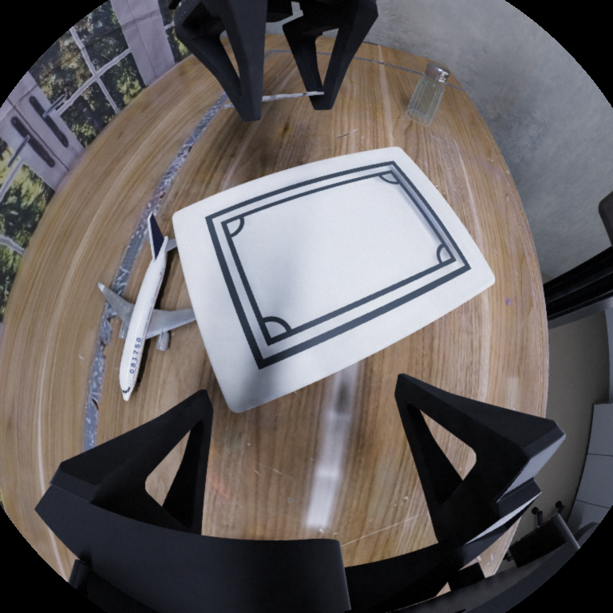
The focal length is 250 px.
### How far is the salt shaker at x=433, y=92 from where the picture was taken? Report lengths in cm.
22.7 cm.

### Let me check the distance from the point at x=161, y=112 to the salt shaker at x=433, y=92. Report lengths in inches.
16.7 in.

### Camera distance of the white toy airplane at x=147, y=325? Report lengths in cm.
17.1 cm.

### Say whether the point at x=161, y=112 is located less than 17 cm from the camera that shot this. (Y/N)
N.

